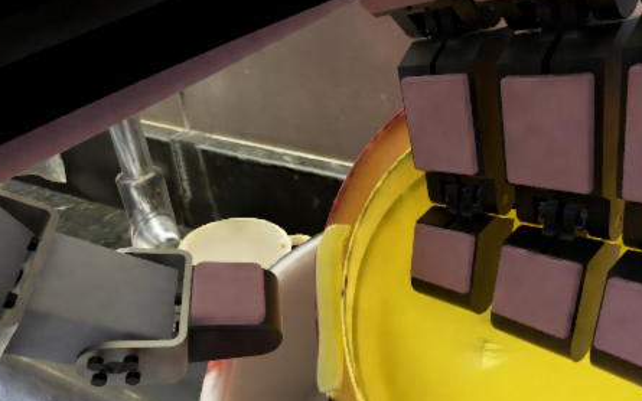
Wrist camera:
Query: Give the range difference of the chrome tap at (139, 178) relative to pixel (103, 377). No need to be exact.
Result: 26 cm
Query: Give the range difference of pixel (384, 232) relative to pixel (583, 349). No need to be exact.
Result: 6 cm
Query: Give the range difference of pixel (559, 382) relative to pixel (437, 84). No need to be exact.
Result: 5 cm
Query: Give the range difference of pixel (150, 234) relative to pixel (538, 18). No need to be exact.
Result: 26 cm
